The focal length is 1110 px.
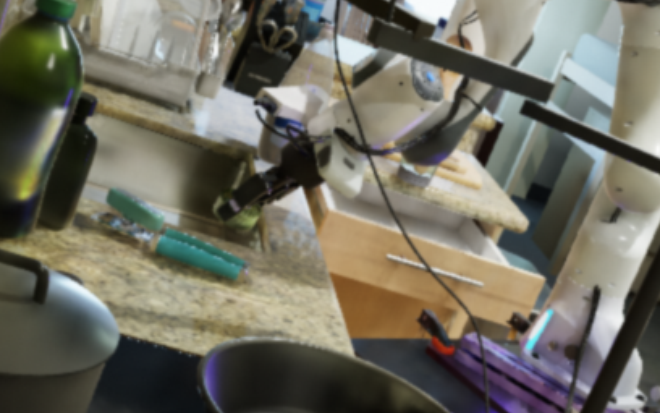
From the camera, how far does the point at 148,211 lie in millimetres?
1454

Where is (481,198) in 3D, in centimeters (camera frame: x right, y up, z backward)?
(33.7, 1.8, -246.5)

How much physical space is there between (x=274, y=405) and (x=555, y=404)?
737 mm

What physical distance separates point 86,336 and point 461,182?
1.738 metres

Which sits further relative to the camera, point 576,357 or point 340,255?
point 340,255

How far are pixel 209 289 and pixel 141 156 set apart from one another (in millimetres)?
721

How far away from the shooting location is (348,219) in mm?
2101

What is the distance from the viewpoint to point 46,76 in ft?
4.145

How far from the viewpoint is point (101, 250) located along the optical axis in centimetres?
140.4

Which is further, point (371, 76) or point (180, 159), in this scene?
point (180, 159)

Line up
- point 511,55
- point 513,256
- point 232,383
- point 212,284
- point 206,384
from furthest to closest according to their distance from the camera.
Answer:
1. point 513,256
2. point 511,55
3. point 212,284
4. point 232,383
5. point 206,384

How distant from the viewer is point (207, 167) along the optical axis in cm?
209.9

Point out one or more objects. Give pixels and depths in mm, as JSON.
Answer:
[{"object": "green bottle", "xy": [10, 143], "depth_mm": 1282}, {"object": "faucet", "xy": [89, 7], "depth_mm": 1571}]

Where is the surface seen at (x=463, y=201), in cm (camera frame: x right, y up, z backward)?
(29.0, 1.1, -240.2)

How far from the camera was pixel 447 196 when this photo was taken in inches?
94.20

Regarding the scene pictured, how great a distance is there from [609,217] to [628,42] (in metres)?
0.276

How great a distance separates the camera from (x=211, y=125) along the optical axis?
85.92 inches

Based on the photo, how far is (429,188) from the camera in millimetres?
2384
